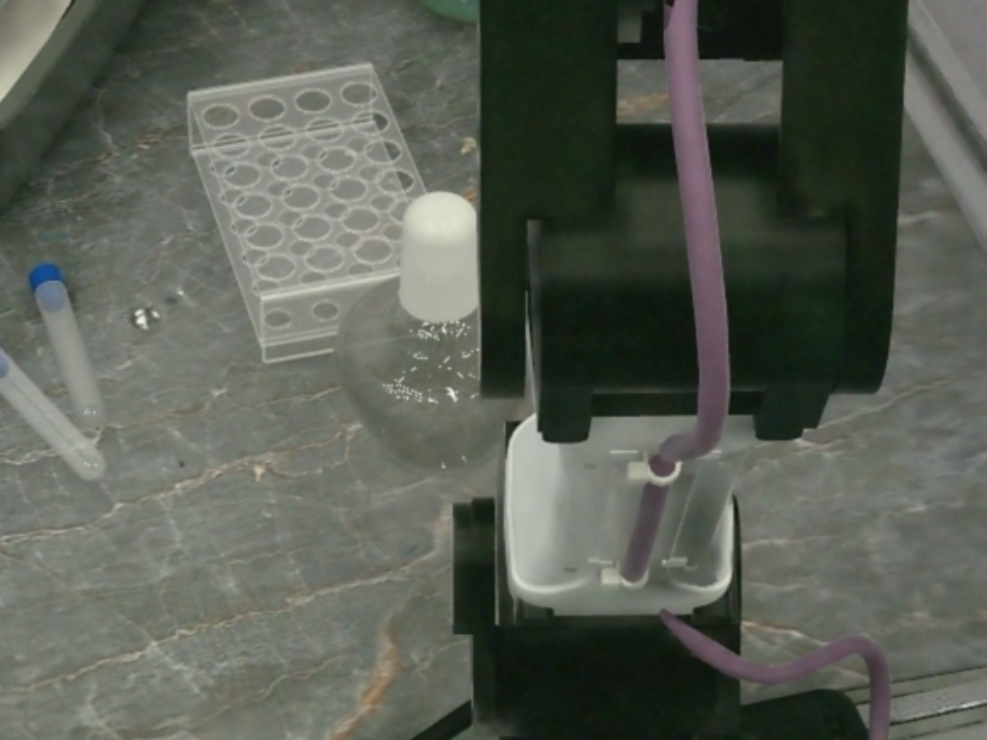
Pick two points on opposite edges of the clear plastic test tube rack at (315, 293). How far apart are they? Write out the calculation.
Physical size ~ 8.2 cm
Edges: (221, 235), (414, 167)
Size in the image = sqrt((414 - 221)**2 + (235 - 167)**2) = 205 px
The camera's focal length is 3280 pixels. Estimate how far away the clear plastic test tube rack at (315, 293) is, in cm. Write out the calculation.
Depth = focal length * physical size / size in the image = 3280 * 8.2 / 205 = 131.2 cm
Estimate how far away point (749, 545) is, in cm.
118.0
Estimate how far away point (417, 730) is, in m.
1.115
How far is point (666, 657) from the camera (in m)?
1.008
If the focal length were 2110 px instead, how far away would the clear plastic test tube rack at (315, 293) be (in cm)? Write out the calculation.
Depth = focal length * physical size / size in the image = 2110 * 8.2 / 205 = 84.4 cm
